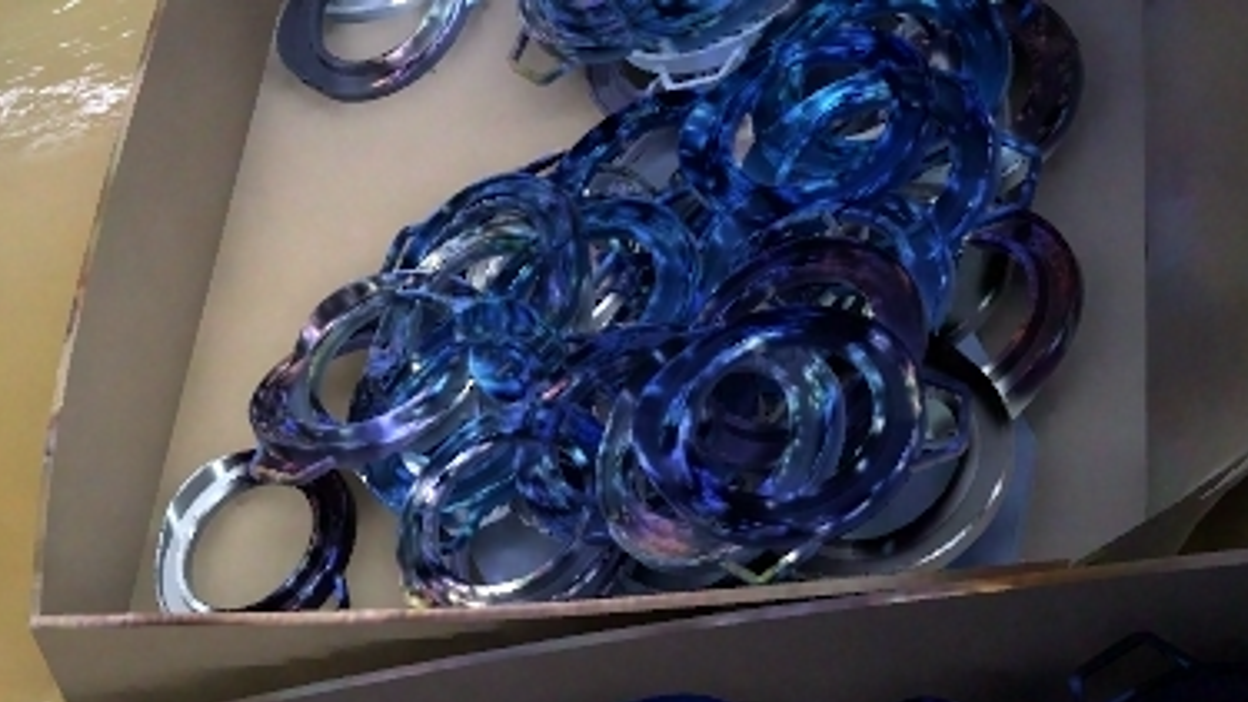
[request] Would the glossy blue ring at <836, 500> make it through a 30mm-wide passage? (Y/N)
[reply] N.
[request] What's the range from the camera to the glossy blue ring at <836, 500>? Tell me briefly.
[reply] That's 584mm.
